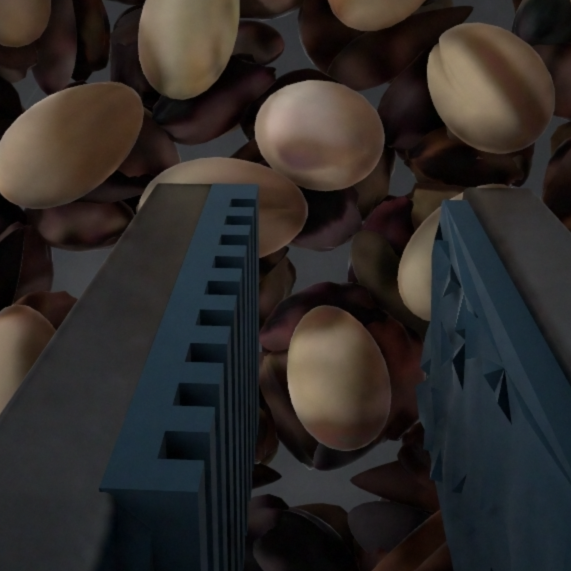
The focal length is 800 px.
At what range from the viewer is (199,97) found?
102mm

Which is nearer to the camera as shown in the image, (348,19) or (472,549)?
(472,549)

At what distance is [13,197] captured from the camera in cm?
9.2

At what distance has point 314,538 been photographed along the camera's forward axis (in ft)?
0.31

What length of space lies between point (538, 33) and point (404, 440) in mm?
54

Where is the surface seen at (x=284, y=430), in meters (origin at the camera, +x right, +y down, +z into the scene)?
(0.000, 0.018, 0.100)

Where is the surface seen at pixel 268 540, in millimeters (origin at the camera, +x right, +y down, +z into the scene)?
(-2, 29, 93)

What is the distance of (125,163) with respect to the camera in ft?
0.33

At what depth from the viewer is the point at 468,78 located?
0.09 meters

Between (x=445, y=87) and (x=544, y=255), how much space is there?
1.67 inches

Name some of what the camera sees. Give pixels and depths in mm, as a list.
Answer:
- nut (331, 341): 88 mm

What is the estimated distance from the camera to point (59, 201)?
93 mm

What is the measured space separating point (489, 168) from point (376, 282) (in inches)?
0.81

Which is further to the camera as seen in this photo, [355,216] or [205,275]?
[355,216]

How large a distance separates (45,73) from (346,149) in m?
0.05

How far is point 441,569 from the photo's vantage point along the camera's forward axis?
7.9cm

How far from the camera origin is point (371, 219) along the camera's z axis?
0.10m
